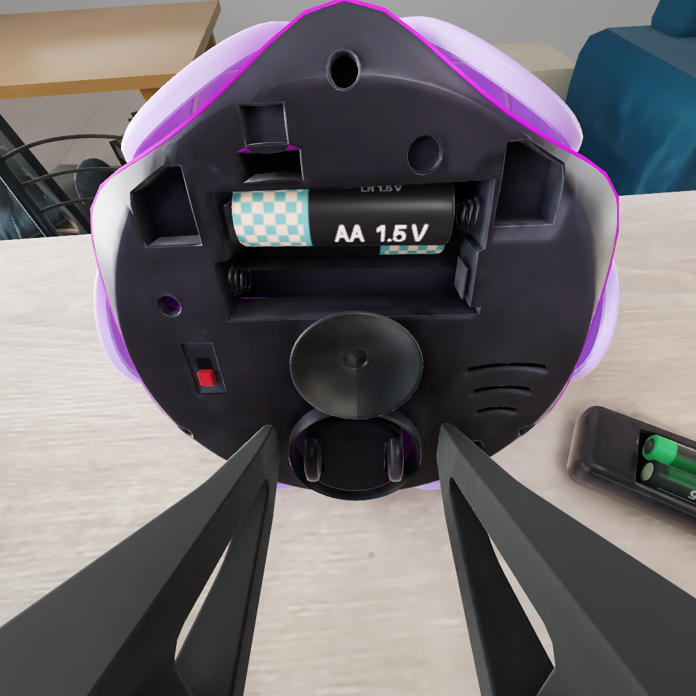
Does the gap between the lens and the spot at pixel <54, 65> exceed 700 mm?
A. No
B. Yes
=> B.
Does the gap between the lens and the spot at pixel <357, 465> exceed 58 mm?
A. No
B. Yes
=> B.
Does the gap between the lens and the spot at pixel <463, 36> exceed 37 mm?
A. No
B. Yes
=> B.
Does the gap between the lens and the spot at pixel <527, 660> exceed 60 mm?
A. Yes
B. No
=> A.
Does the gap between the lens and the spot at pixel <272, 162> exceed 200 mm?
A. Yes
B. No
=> B.
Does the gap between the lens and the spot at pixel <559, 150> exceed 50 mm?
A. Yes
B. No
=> A.
